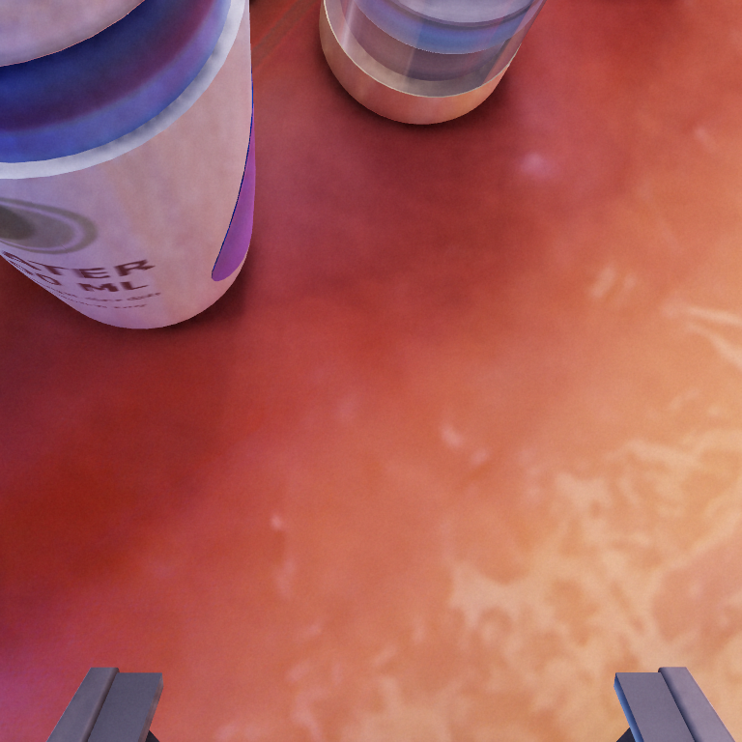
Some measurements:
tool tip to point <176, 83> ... 10.7 cm
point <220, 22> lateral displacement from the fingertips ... left 2.6 cm
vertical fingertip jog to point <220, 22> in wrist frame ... up 11.1 cm
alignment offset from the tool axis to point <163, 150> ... left 3.6 cm, up 9.3 cm
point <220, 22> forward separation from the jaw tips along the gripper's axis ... 1.3 cm
